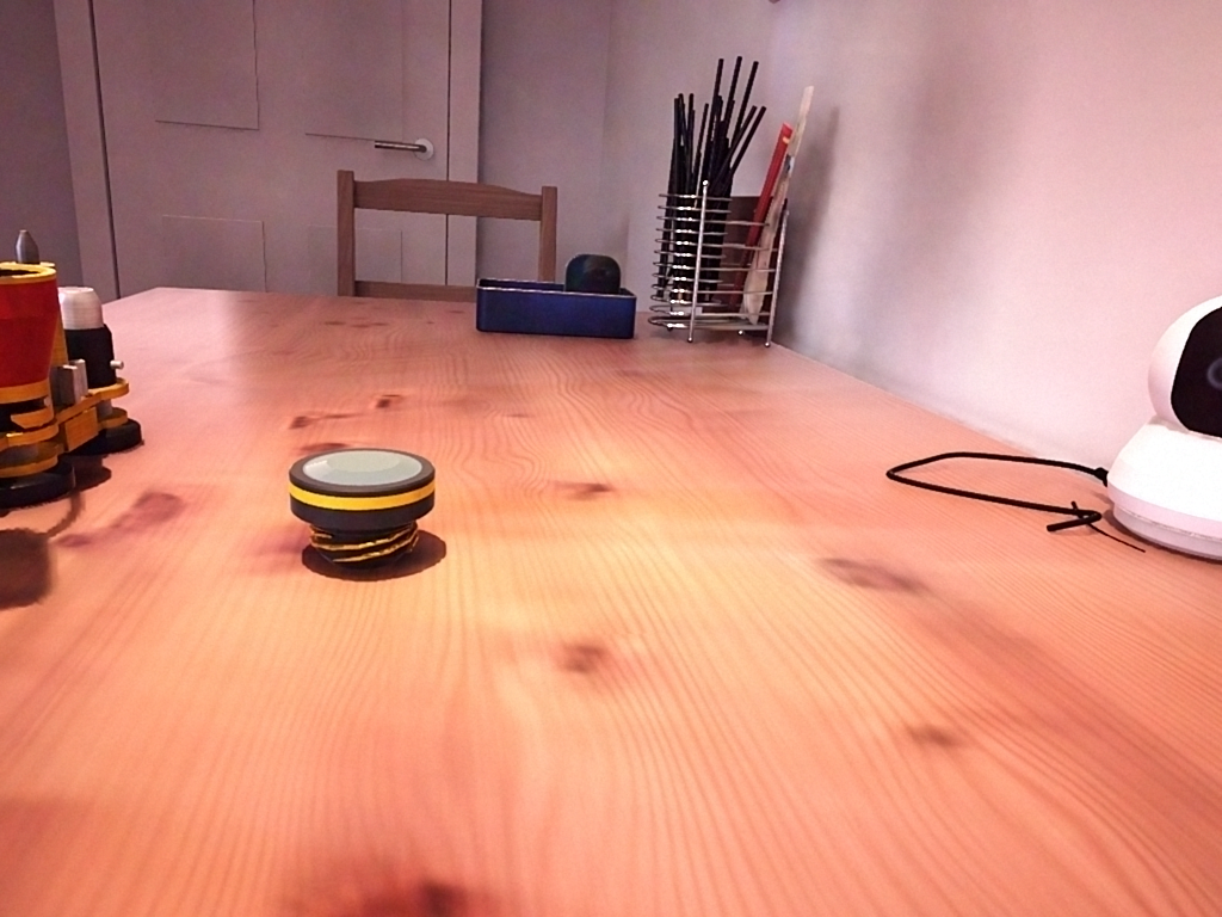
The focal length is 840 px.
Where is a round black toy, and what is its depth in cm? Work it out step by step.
Pixel: (362, 524)
Opposite edges: (290, 508), (433, 508)
Size in pixels = 433 - 290 = 143 px
True size ≈ 4.9 cm
Depth = focal length × true size / size in pixels = 840 × 4.9 / 143 = 28.8 cm
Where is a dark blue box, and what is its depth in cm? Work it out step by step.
Pixel: (545, 299)
Opposite edges: (476, 304), (635, 314)
Size in pixels = √((635 - 476)² + (314 - 304)²) = 159 px
True size ≈ 16.8 cm
Depth = focal length × true size / size in pixels = 840 × 16.8 / 159 = 88.8 cm
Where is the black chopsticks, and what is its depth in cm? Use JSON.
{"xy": [720, 135], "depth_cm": 87.8}
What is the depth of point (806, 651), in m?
0.27
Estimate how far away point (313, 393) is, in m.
0.57
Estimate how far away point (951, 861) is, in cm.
18.6
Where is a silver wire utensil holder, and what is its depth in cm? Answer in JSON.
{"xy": [723, 324], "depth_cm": 93.8}
